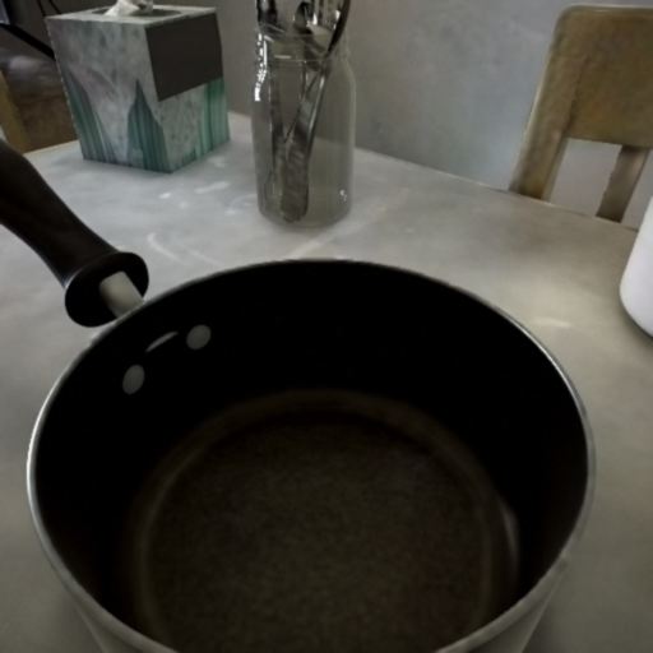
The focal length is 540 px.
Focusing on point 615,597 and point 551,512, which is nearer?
point 551,512

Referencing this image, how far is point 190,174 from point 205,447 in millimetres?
354

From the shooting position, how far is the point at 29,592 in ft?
0.645

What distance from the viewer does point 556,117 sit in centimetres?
46.4

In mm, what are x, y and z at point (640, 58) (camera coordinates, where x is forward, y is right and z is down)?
(424, 248, -212)

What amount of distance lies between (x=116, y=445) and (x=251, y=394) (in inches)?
2.85

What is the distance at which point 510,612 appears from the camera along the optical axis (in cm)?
11.2

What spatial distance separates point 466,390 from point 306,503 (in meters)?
0.082

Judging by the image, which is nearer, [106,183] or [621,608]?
[621,608]

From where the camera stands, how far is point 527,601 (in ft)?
0.375

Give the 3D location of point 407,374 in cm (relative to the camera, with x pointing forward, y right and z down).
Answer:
(25.3, 3.8, 2.3)

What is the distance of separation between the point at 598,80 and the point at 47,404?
473 millimetres

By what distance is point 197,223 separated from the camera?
43.8 cm

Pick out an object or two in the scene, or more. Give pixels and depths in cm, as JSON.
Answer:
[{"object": "black pot", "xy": [422, 463], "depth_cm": 23.8}, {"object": "clear glass cutlery jar", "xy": [315, 88], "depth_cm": 36.2}]

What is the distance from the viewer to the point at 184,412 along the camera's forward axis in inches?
9.63

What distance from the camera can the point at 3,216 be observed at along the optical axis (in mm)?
223

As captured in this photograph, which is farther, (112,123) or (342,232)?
(112,123)

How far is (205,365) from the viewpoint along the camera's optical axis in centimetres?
24.2
